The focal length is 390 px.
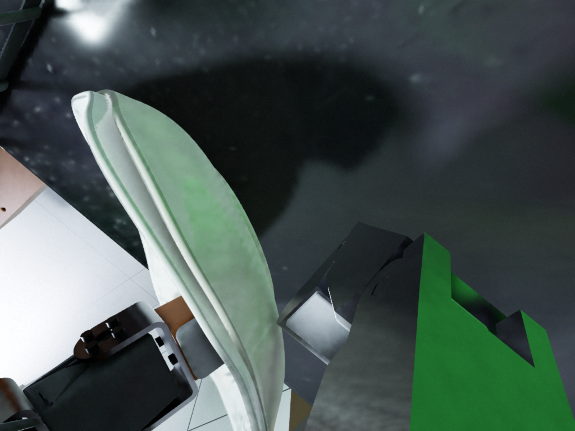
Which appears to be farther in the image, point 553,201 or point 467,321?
point 553,201

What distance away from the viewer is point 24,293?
1.501 meters

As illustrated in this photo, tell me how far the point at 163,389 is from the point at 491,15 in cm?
23.5

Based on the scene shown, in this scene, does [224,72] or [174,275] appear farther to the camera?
[224,72]

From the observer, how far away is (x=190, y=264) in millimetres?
113

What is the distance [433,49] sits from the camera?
21.6cm

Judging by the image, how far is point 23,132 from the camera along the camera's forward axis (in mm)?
258

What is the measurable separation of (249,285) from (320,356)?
0.041 meters

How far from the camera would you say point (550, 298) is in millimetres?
304

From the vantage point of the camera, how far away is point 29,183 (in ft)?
2.849

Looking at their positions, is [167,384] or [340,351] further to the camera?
[167,384]

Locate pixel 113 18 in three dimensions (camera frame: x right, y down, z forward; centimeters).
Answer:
(-9.7, -11.0, 21.8)

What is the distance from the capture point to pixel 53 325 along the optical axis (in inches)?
62.54

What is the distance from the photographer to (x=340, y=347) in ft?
0.462

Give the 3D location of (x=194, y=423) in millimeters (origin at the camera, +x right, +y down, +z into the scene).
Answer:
(-197, 441, 825)

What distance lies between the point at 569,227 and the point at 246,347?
0.827ft

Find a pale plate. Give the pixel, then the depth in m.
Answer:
(226, 262), 0.128 m

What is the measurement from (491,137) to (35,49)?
0.279m
